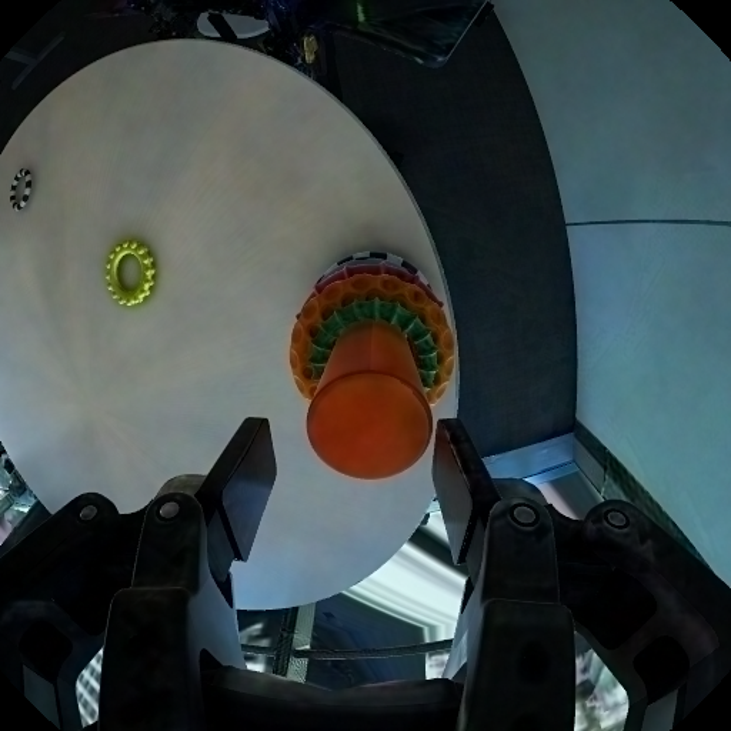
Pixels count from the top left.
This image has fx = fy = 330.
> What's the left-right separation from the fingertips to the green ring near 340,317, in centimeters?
The side offset from the fingertips to the green ring near 340,317 works out to 0.7 cm left.
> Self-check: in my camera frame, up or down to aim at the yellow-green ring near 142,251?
From the wrist cam's viewpoint, getting the tool on the yellow-green ring near 142,251 means going up.
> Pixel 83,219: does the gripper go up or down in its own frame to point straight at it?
In the gripper's own frame, the vertical direction toward pixel 83,219 is up.
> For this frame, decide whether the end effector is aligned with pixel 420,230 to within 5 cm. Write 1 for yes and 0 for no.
0
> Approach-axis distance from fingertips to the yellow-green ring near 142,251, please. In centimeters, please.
In the pointing direction, the distance still to close between the jaws and the yellow-green ring near 142,251 is 19.0 cm.
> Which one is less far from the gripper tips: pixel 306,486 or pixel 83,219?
Of pixel 83,219 and pixel 306,486, the fingertips are closer to pixel 306,486.
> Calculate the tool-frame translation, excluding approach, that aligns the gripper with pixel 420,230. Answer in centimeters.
Aligning the claw with pixel 420,230 in the tool frame takes 5.0 cm right and 7.6 cm up.
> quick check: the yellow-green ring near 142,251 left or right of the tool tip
To bring the tool in line with the yellow-green ring near 142,251, nudge it left.
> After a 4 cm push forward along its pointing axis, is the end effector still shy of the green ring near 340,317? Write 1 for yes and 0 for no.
1
